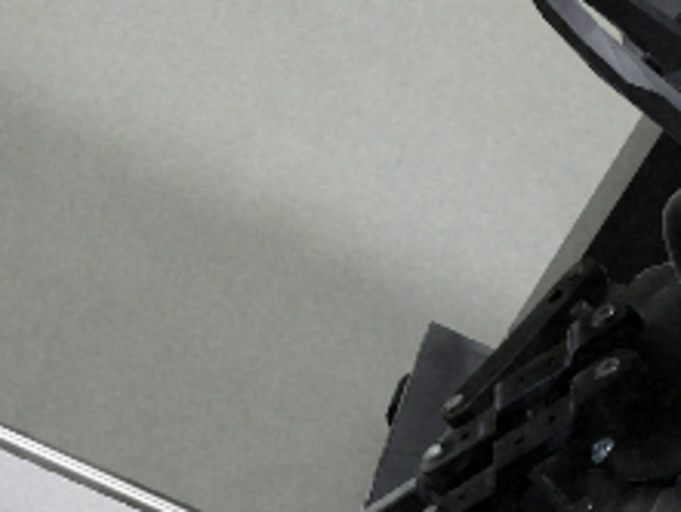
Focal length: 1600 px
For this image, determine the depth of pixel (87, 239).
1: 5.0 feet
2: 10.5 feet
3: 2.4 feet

1

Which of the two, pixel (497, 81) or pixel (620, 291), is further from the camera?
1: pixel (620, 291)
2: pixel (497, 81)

2

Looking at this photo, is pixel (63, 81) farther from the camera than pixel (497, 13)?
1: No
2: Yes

1

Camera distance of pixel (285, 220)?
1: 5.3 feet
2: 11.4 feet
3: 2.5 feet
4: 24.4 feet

1

